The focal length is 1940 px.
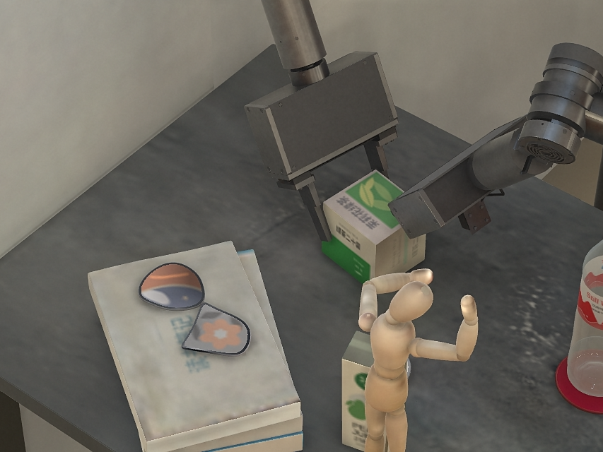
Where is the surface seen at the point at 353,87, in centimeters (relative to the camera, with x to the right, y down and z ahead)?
(5.5, -14.7, 205.5)

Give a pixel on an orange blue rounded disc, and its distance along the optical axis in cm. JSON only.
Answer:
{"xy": [171, 277], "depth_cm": 196.5}

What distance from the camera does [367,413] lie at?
69.43 inches

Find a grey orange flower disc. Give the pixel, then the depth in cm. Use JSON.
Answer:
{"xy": [210, 337], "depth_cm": 190.5}

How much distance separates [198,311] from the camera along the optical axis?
1936 millimetres

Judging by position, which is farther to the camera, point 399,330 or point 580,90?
point 580,90

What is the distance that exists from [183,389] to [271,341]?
107 mm

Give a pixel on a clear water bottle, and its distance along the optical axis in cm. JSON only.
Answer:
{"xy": [594, 359], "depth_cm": 192.3}

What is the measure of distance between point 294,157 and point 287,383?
27.0cm

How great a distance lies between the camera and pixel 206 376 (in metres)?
1.877

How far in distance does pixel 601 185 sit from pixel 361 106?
37.0 centimetres

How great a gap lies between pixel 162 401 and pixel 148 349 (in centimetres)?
6.7

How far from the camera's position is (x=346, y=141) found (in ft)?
6.751

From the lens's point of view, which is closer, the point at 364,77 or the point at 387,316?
the point at 387,316

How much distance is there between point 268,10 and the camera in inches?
79.19

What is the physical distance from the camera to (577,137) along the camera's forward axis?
5.866 feet

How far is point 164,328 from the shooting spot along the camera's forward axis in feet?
6.288

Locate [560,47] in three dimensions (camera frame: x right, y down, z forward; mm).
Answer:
(241, -167, 1811)

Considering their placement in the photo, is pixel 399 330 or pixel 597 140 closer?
pixel 399 330

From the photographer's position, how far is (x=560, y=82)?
5.871 ft
